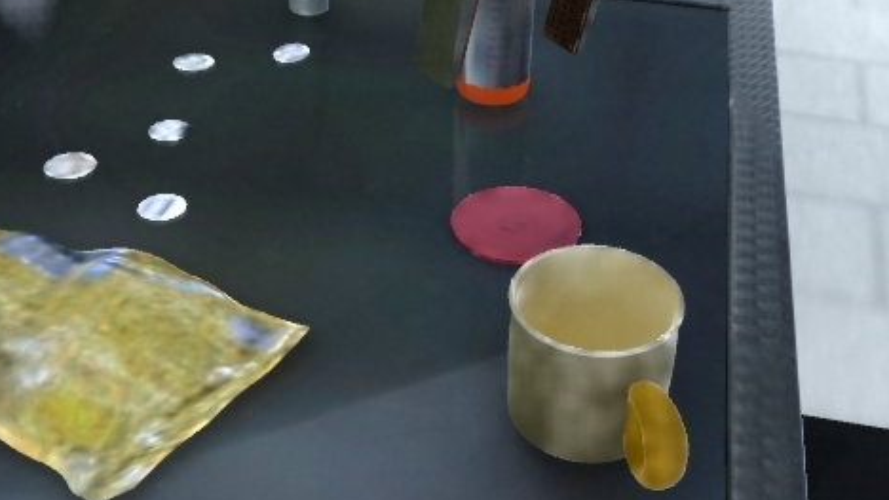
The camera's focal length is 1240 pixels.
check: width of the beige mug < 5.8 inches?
yes
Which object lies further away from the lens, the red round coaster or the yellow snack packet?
the red round coaster
